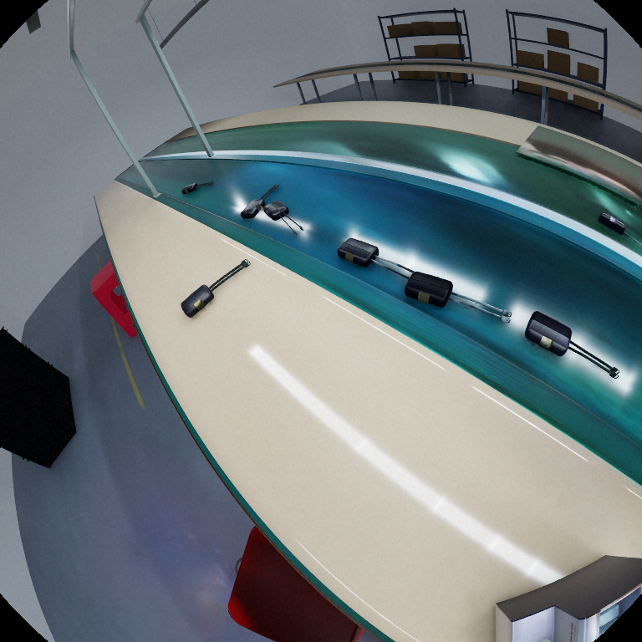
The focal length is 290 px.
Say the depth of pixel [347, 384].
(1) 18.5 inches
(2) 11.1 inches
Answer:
(1)
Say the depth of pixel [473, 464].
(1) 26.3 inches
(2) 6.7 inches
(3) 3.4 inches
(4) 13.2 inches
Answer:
(4)
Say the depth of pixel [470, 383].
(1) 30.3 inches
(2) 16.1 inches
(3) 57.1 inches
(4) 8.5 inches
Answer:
(2)
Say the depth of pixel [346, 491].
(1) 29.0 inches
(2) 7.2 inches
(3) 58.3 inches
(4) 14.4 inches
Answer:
(4)
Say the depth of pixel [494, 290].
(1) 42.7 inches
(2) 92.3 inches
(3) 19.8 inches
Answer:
(3)
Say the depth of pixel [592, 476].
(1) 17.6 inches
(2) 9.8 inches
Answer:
(2)
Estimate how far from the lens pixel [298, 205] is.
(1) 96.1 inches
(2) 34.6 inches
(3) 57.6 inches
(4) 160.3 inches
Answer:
(2)
